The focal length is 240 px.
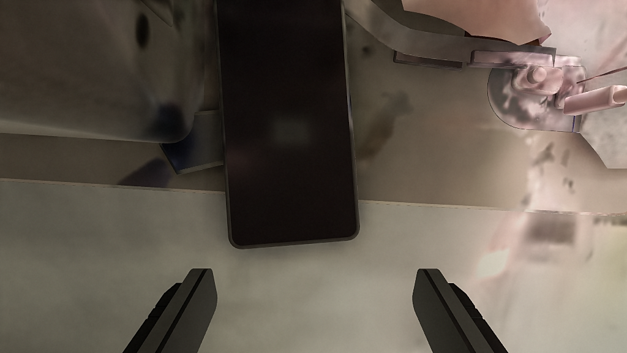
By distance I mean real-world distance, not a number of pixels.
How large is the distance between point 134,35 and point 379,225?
161 mm

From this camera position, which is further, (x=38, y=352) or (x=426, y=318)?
(x=38, y=352)

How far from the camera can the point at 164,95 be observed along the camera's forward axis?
121 mm

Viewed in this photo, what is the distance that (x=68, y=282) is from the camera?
0.162 meters

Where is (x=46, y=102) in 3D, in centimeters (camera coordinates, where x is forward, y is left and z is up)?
(7.1, 7.8, 2.2)

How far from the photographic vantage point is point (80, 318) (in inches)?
6.45

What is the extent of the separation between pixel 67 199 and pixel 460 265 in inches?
10.44

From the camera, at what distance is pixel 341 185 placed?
139 millimetres

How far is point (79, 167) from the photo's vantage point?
0.516 ft

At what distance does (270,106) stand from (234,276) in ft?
0.373

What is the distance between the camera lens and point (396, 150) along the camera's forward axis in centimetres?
15.7

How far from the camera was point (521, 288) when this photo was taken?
6.45 inches

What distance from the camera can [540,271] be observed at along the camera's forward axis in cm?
16.3

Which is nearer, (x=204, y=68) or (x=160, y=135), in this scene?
(x=160, y=135)

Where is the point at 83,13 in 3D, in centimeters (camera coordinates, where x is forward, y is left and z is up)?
(7.8, 7.4, 5.2)

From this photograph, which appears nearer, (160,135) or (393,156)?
(160,135)

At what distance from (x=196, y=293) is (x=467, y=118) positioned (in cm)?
17.7
